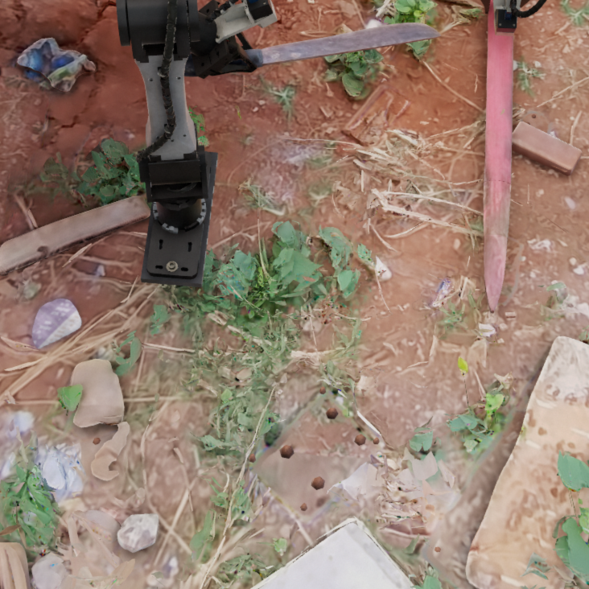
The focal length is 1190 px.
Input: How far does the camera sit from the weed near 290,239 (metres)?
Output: 1.77 meters.
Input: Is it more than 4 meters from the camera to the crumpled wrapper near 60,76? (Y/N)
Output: N.
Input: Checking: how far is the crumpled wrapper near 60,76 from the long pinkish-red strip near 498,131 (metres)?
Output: 0.69 meters.
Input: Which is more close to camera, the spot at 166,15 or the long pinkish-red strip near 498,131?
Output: The spot at 166,15.
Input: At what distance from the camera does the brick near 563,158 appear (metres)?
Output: 1.83 meters.
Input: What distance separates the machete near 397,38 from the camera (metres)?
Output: 1.83 meters.
